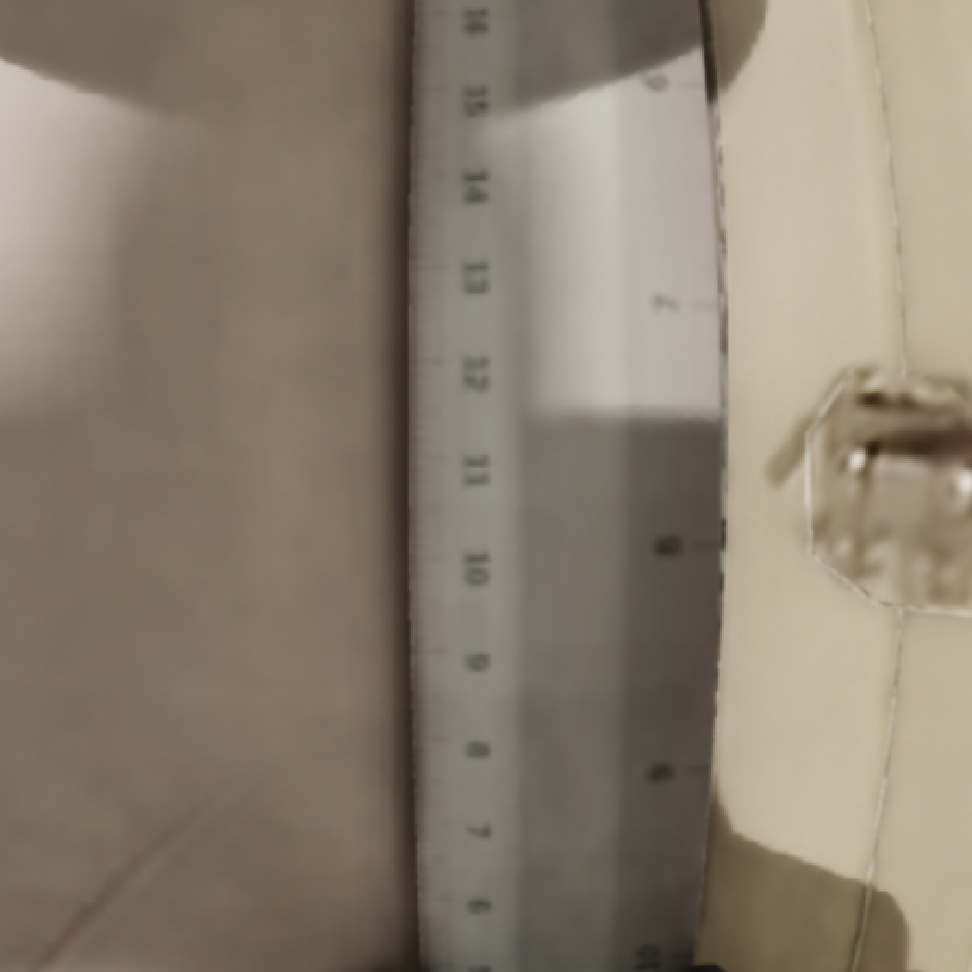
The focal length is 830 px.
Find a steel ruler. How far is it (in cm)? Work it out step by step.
Position in the image: (591, 969)
Edge pixels: (409, 425), (722, 425)
Size in pixels = 722 − 409 = 313 px
Real size ≈ 3.3 cm
Distance = focal length × real size ÷ size in pixels = 830 × 3.3 ÷ 313 = 8.8 cm
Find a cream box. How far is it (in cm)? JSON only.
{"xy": [867, 767], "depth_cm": 9.2}
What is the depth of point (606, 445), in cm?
8.5
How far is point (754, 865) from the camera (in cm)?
10.5
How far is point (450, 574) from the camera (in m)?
0.085
